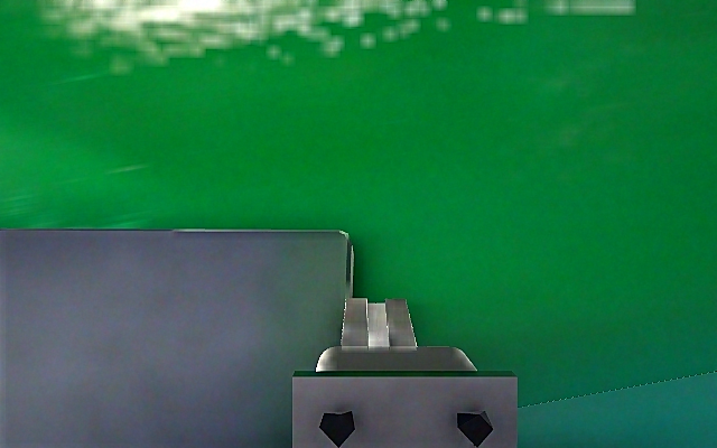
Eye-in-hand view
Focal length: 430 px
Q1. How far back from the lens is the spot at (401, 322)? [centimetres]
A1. Roughly 12.6 cm.

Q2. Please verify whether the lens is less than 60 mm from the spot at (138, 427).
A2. no

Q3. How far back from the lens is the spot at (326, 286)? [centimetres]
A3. 15.3 cm.

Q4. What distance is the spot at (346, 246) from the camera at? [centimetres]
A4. I'd say 15.8 cm.

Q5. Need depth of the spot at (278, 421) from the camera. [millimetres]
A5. Close to 137 mm.

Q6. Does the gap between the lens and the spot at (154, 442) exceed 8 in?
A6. no

